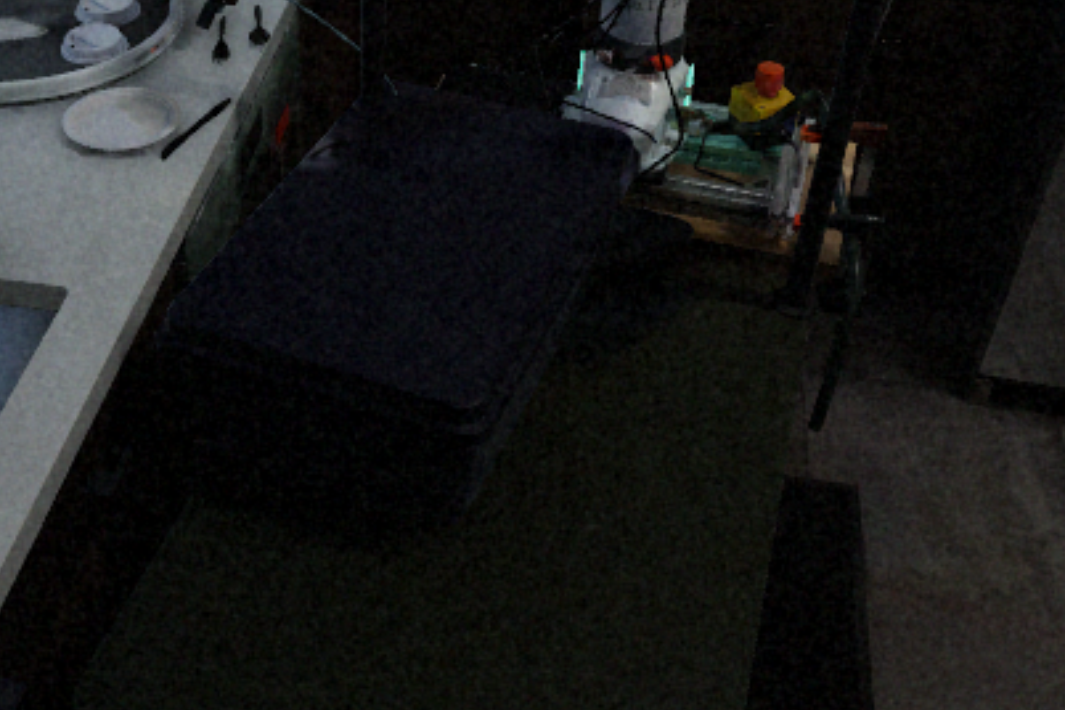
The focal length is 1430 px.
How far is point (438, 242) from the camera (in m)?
1.584
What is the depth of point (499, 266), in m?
1.549
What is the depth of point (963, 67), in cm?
257.6
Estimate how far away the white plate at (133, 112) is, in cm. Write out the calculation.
Physical size ≈ 15.1 cm
Edge pixels: (61, 119), (179, 119)
Size in the image = 179 - 61 = 118 px
Distance from the camera = focal length * physical size / size in the image = 1430 * 15.1 / 118 = 183.0 cm
